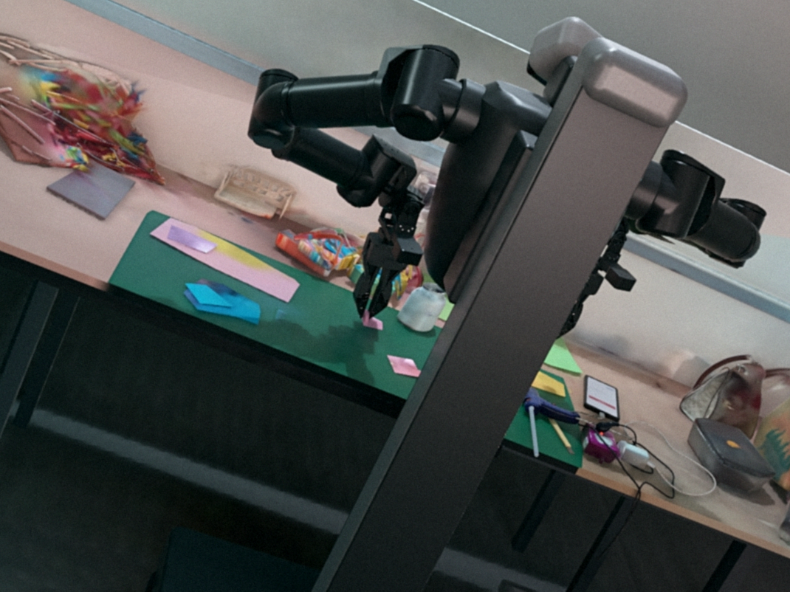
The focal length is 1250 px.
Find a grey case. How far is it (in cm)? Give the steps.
Pixel: (724, 465)
Endpoints: (696, 417), (757, 489)
Size in pixels = sqrt((757 - 696)**2 + (489 - 417)**2) = 94 px
Actual size ~ 19.5 cm
Distance from the camera = focal length * actual size / size in pixels = 1250 * 19.5 / 94 = 259.3 cm
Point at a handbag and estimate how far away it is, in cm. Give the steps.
Pixel: (742, 407)
Endpoints: (696, 380), (762, 401)
Size in pixels = sqrt((762 - 696)**2 + (401 - 380)**2) = 69 px
Actual size ~ 15.5 cm
Distance from the camera = focal length * actual size / size in pixels = 1250 * 15.5 / 69 = 280.8 cm
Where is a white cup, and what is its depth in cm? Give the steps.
Pixel: (432, 305)
Endpoints: (408, 297), (438, 316)
Size in pixels = sqrt((438 - 408)**2 + (316 - 297)**2) = 36 px
Actual size ~ 7.7 cm
Distance from the camera = focal length * actual size / size in pixels = 1250 * 7.7 / 36 = 267.4 cm
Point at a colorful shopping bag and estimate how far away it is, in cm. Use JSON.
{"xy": [784, 437], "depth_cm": 272.3}
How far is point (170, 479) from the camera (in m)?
3.053
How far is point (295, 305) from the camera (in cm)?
242.6
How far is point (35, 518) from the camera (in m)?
2.696
